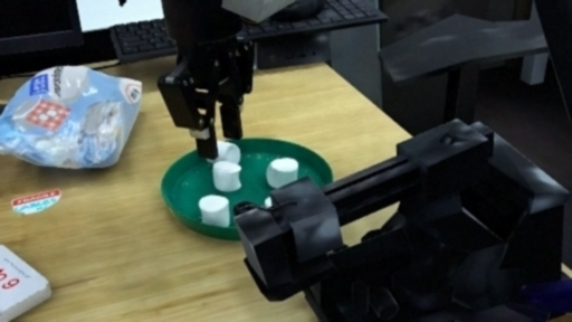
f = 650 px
Q: What's the camera's distance to pixel x=5, y=155?
A: 805 mm or so.
Q: Tell me which of pixel x=46, y=6 and pixel x=295, y=304 is more distant from the lens.
A: It would be pixel x=46, y=6.
Q: How far does pixel x=451, y=131 lie from the point of view of this shot?
A: Around 513 mm.
